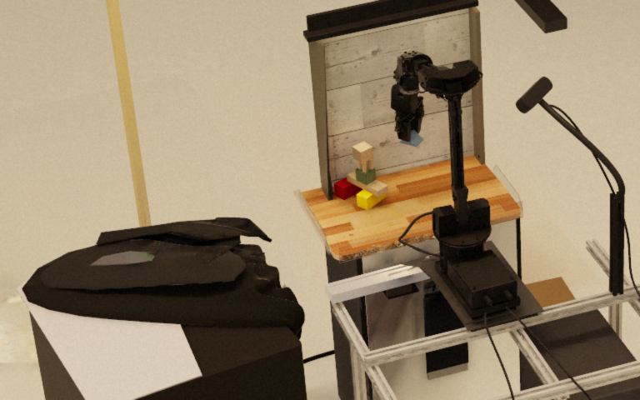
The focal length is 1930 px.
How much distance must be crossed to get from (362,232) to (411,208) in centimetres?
12.5

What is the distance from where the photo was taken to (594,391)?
3.443 meters

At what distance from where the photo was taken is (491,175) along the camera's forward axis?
12.952 feet

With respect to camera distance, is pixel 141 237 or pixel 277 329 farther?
pixel 141 237

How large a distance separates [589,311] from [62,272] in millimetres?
1036

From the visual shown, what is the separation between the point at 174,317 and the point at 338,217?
0.409 metres

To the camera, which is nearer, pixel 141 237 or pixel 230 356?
pixel 230 356

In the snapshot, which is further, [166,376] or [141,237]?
[141,237]

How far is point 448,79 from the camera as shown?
3448 mm

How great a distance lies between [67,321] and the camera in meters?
3.716

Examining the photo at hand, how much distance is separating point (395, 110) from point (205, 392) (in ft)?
2.234

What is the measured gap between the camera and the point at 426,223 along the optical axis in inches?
150.26

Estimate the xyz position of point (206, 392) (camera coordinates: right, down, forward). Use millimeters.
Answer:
(-210, 354, 3559)

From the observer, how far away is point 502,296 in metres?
3.491

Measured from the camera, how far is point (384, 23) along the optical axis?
3.771 meters

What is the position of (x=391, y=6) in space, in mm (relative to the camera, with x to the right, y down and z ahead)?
(139, -379, 3778)

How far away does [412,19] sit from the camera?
3.786m

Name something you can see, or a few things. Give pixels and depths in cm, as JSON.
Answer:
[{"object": "black jacket", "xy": [117, 286], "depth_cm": 372.8}, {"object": "plain wooden plank", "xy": [351, 177], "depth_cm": 389.7}, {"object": "yellow block", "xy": [365, 202], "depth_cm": 386.3}]
